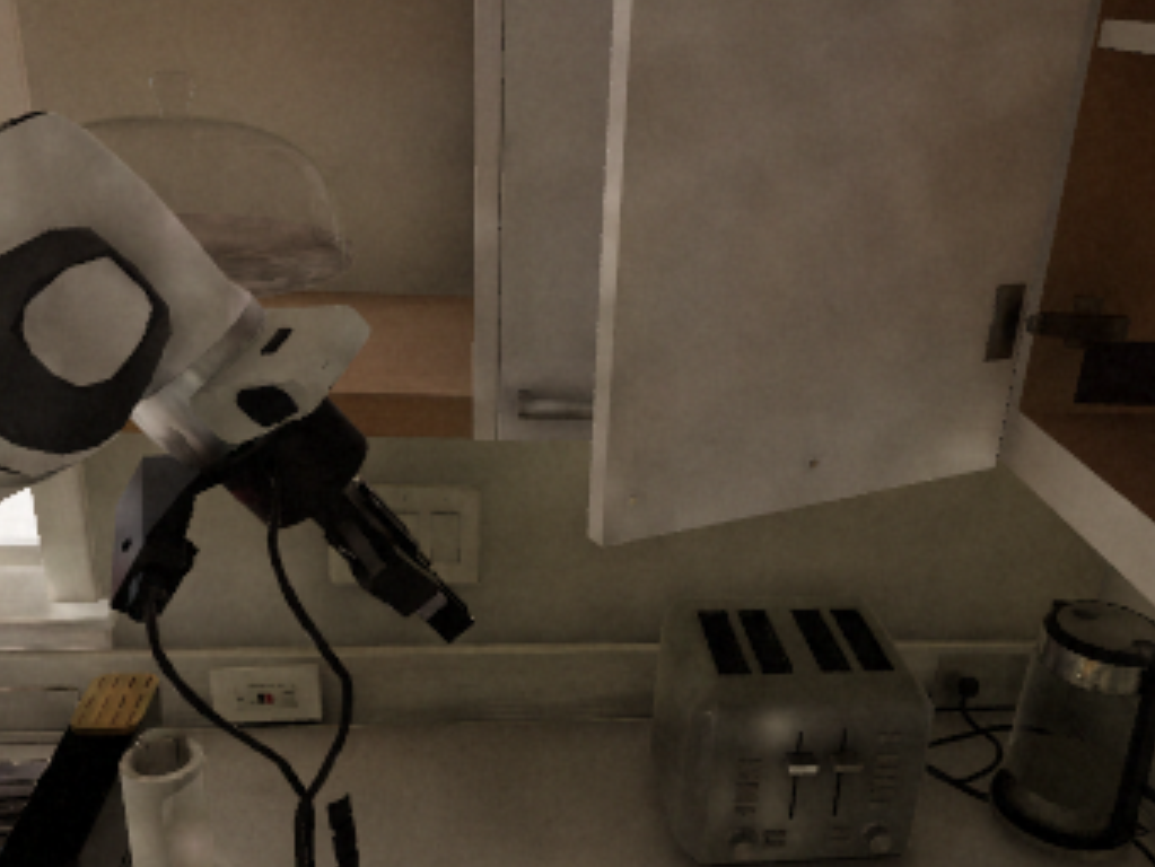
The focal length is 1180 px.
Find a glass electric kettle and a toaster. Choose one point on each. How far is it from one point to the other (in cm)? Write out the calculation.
Glass electric kettle: pixel (1105, 723), depth ~ 125.1 cm
Toaster: pixel (733, 746), depth ~ 118.8 cm
Difference in the image plane ~ 39.7 cm
Depth difference = 125.1 - 118.8 = 6.3 cm
Straight-line distance = sqrt(difference in the image plane**2 + depth difference**2) = sqrt(39.7**2 + 6.3**2) = 40.2 cm
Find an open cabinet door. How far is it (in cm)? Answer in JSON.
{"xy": [797, 238], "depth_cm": 80.0}
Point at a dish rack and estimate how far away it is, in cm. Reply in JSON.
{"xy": [11, 855], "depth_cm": 95.2}
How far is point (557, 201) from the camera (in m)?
0.915
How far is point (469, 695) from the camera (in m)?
1.451
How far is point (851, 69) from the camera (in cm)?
76.9
